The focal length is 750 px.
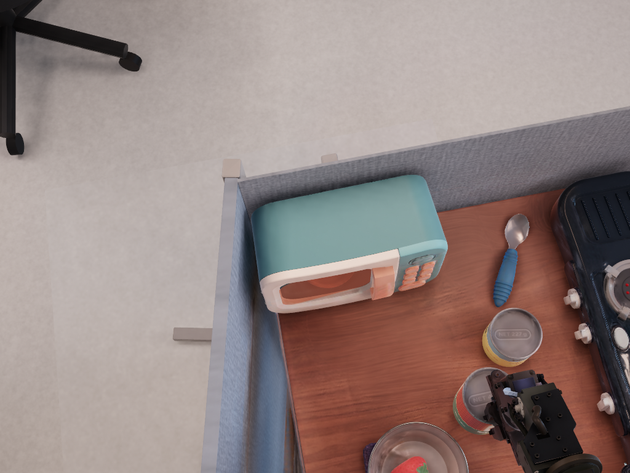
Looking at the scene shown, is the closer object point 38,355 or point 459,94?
point 38,355

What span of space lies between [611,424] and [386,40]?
4.315 feet

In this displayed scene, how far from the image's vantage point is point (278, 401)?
1.457 m

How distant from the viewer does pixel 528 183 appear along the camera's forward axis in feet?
3.414

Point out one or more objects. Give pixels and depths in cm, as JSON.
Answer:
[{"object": "spoon", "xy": [501, 292], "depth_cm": 100.0}, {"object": "teal toy microwave", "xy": [353, 225], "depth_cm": 89.2}]

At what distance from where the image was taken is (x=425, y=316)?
100.6cm

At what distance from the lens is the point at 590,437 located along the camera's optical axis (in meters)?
0.944

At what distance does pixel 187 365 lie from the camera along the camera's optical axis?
5.635ft

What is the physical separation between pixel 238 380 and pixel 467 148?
0.393 metres

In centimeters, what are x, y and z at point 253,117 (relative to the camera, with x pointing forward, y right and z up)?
(193.6, -15.9, 30.9)

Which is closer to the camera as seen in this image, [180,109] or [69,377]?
[69,377]

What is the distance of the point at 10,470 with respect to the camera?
1651 mm

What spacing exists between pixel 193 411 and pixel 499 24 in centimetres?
127.6

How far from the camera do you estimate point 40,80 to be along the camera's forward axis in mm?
1997

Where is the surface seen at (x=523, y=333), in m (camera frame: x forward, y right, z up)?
(0.944, 0.263, -0.123)

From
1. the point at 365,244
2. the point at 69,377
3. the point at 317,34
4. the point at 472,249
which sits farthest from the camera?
the point at 317,34

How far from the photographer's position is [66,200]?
1872 millimetres

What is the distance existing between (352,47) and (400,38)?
0.130 metres
